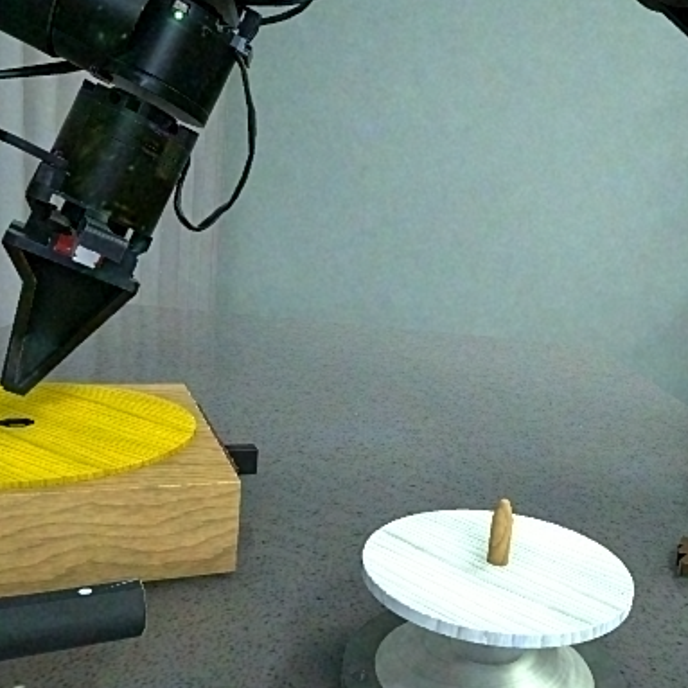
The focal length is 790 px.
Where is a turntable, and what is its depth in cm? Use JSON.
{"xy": [523, 615], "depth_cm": 25.5}
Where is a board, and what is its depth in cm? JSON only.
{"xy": [51, 441], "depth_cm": 37.1}
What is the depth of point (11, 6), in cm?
35.4
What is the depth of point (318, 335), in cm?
101.4
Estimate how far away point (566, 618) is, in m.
0.26
